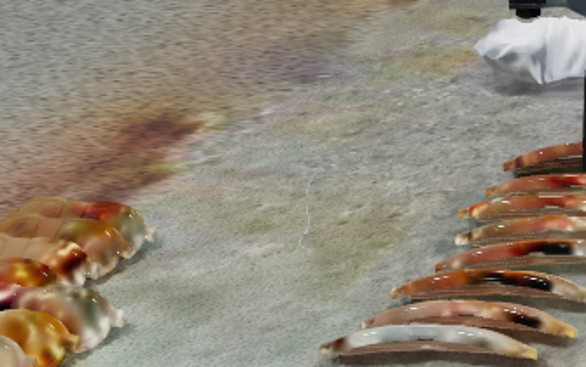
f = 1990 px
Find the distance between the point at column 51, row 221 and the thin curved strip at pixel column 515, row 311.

1.2 feet

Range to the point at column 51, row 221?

4.6 feet

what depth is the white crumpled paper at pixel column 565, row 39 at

5.2 feet

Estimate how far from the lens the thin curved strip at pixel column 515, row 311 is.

3.8 feet

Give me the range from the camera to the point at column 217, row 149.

5.1 feet

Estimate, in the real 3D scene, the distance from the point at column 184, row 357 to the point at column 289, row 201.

0.8 feet

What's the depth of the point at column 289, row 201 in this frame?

4.7 feet

